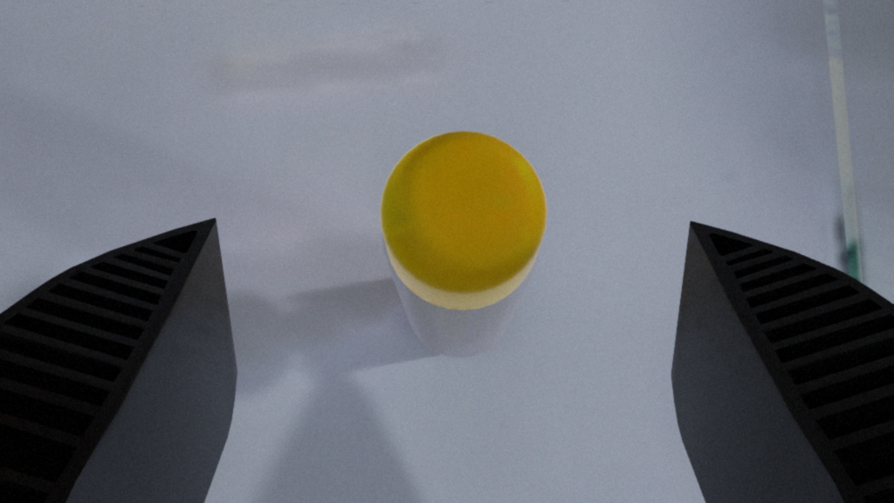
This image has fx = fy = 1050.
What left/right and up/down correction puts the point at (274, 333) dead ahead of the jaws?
left by 3.7cm / down by 5.2cm
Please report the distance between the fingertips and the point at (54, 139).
12.8cm
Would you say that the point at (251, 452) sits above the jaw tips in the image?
no
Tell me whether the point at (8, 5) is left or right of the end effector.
left
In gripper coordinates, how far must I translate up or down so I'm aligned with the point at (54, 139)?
down by 2.0cm
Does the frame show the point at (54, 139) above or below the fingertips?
above
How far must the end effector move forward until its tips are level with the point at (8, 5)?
11.3cm
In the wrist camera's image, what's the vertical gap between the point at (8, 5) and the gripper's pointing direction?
up by 0.4cm
